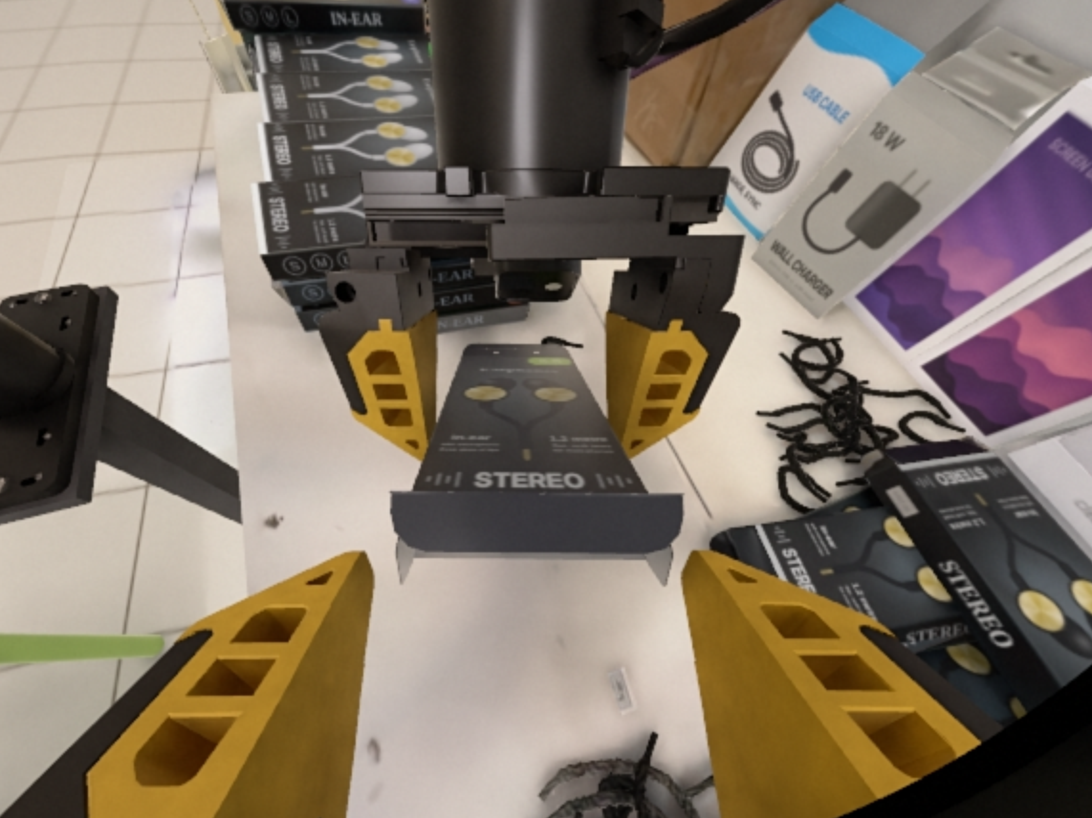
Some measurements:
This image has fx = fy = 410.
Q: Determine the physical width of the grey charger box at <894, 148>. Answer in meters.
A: 0.094 m.
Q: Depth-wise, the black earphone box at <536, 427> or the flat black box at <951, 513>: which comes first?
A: The black earphone box.
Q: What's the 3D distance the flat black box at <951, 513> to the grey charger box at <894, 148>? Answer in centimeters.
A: 27.3 cm.
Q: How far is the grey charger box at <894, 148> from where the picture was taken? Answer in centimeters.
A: 30.7 cm.
